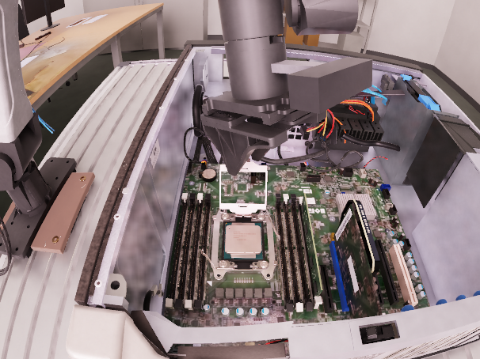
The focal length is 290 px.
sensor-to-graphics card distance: 26.2 centimetres
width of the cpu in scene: 4.5 centimetres
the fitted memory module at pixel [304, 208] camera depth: 36.1 centimetres
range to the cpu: 32.9 centimetres
